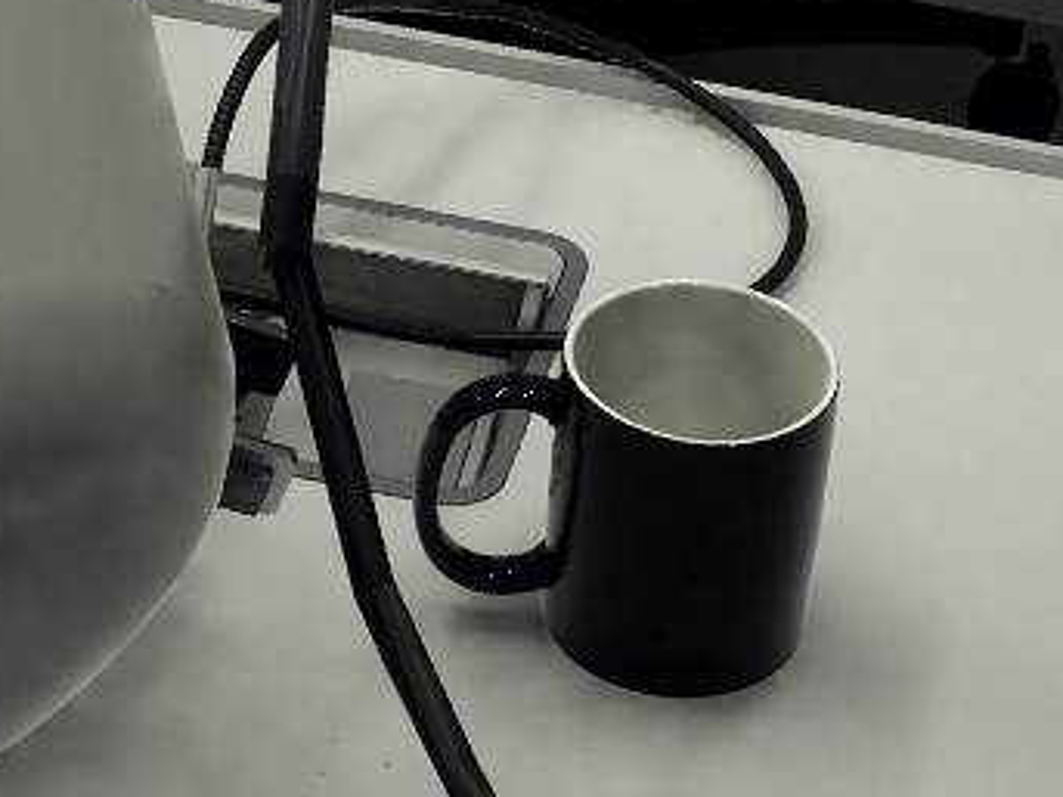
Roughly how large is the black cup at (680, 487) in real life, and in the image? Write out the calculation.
Real span ≈ 12.0 cm
Edges: (421, 446), (824, 511)
Span in the image = sqrt((824 - 421)^2 + (511 - 446)^2) = 408 px
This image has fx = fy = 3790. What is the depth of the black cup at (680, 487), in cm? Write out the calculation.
Distance from the camera = focal length * real span / span in the image = 3790 * 12.0 / 408 = 111.5 cm
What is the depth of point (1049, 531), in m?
1.214
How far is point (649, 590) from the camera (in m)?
1.105
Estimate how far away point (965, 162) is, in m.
1.392
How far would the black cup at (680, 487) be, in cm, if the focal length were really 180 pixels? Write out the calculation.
Distance from the camera = focal length * real span / span in the image = 180 * 12.0 / 408 = 5.3 cm
